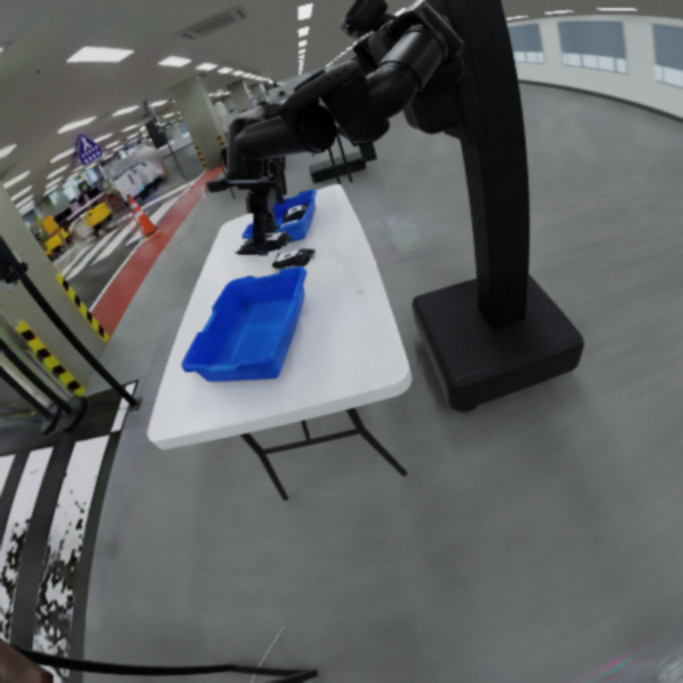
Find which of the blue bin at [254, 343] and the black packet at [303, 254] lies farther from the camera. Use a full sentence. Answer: Of the blue bin at [254, 343] and the black packet at [303, 254], the one with the larger depth is the black packet.
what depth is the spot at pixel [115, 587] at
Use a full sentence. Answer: The spot at pixel [115, 587] appears at a camera distance of 107.0 centimetres.
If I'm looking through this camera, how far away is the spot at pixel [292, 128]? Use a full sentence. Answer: The camera is separated from the spot at pixel [292, 128] by 44.6 centimetres.
